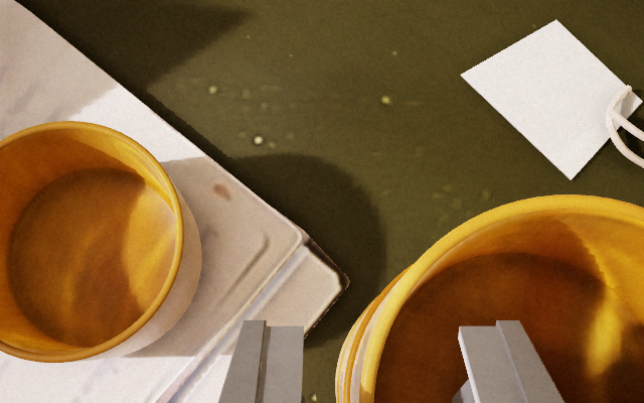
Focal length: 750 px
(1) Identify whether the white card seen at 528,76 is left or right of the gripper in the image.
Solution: right
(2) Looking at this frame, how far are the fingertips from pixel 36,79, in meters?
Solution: 0.24
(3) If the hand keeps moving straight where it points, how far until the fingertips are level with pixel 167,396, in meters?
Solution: 0.11
